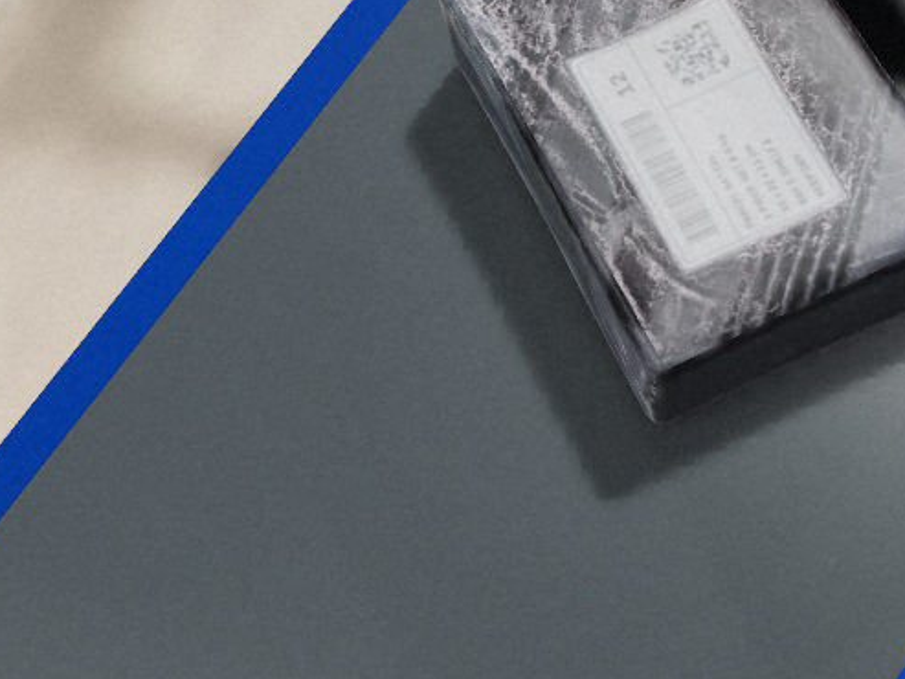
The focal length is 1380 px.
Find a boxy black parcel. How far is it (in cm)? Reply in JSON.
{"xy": [777, 248], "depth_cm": 76.6}
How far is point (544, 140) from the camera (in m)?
0.816
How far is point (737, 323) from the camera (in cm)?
75.8
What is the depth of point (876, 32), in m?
0.902
